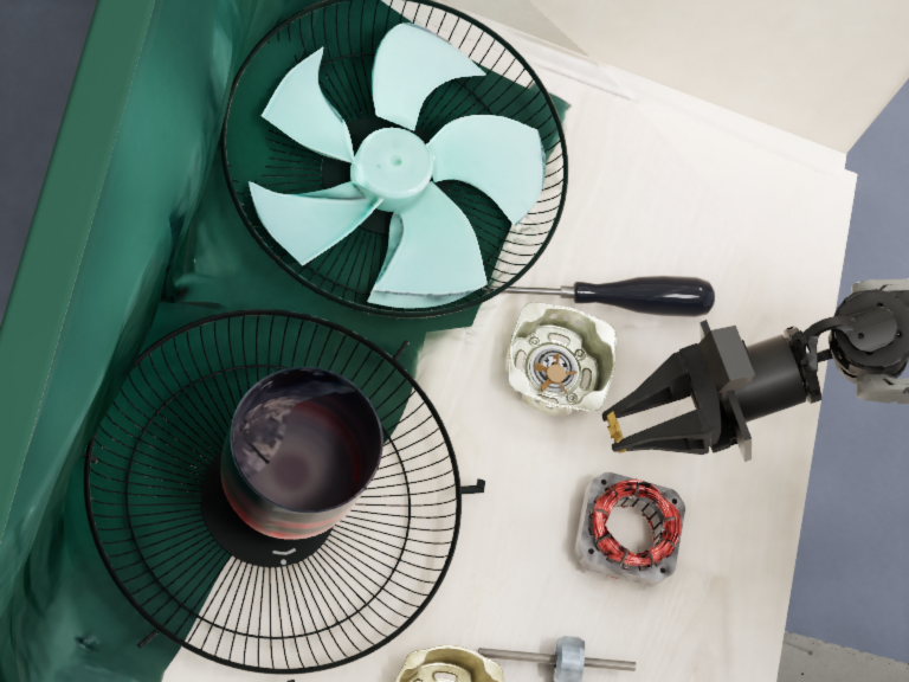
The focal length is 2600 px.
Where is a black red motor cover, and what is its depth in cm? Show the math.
Pixel: (320, 470)
Opposite edges: (260, 532), (339, 374)
Size in pixels = √((339 - 260)² + (532 - 374)²) = 177 px
Actual size ≈ 13.5 cm
Distance from the camera = focal length · actual size / size in pixels = 2600 · 13.5 / 177 = 198.3 cm
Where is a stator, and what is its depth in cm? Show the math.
Pixel: (599, 551)
Opposite edges: (581, 517), (680, 542)
Size in pixels = √((680 - 581)² + (542 - 517)²) = 102 px
Actual size ≈ 8.2 cm
Distance from the camera = focal length · actual size / size in pixels = 2600 · 8.2 / 102 = 209.0 cm
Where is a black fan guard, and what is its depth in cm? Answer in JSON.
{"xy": [245, 536], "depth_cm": 204.1}
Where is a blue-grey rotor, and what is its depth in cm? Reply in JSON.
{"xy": [567, 664], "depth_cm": 202.6}
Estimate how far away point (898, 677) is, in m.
2.677
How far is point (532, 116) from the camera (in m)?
2.219
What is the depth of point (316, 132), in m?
2.154
